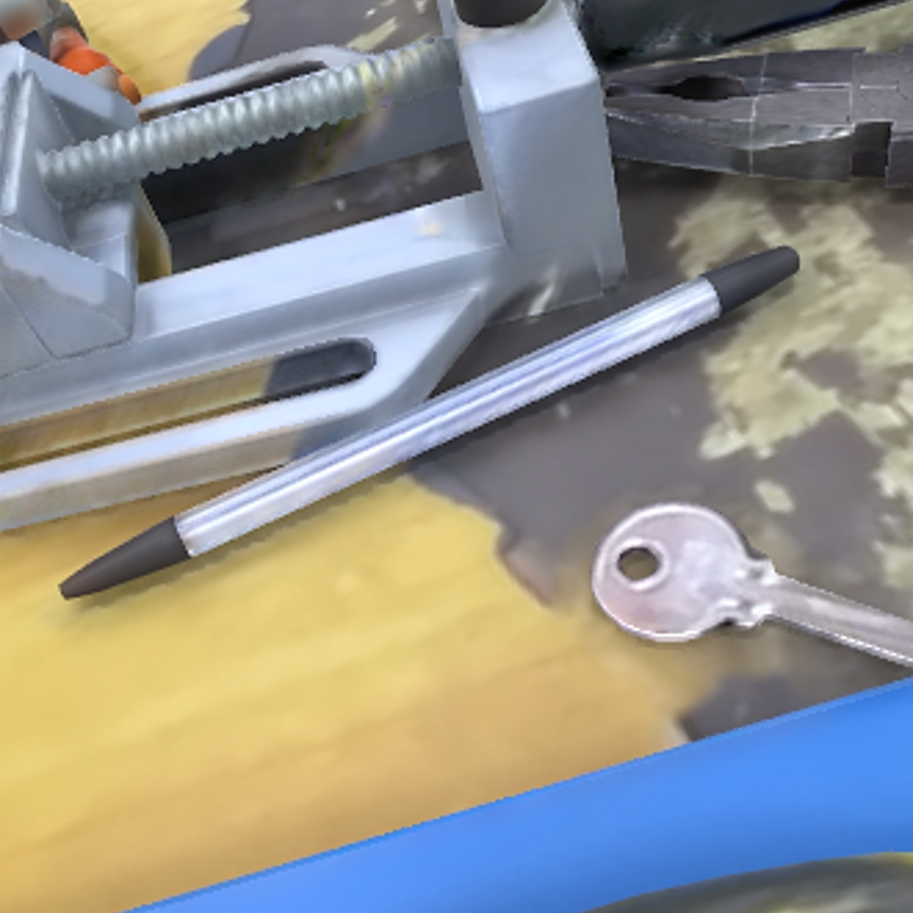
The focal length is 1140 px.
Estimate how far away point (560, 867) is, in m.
0.119
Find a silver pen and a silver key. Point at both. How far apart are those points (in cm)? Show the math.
Silver pen: at (405, 427), depth ~ 18.9 cm
Silver key: at (729, 582), depth ~ 16.3 cm
Gap in the image plane ~ 5.0 cm
Depth gap = 18.9 - 16.3 = 2.6 cm
Total distance = sqrt(gap in the image plane**2 + depth gap**2) = sqrt(5.0**2 + 2.6**2) = 5.6 cm
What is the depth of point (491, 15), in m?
0.187
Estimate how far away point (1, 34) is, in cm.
24.8
